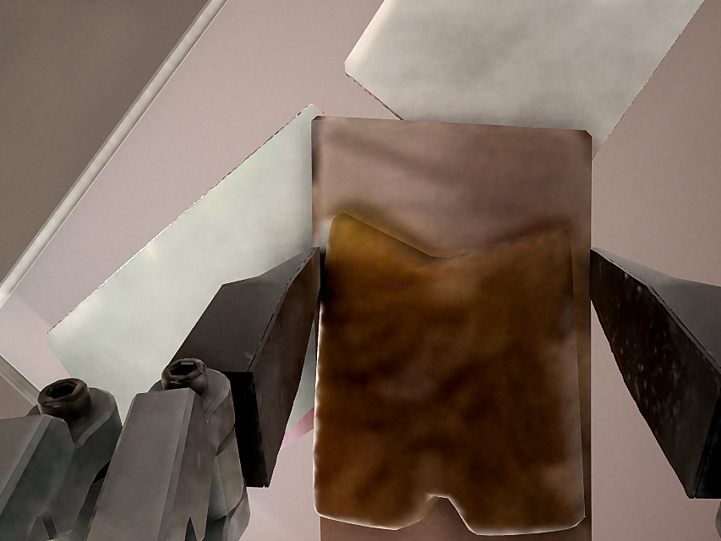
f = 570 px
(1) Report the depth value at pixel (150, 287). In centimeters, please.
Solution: 14.1 cm
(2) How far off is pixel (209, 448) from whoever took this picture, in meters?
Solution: 0.064 m
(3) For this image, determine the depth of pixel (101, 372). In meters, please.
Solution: 0.143 m
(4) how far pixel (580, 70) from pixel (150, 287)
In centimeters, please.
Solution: 11.2 cm
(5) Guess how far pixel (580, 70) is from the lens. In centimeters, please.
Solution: 12.5 cm
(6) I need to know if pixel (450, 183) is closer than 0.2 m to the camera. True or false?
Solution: true
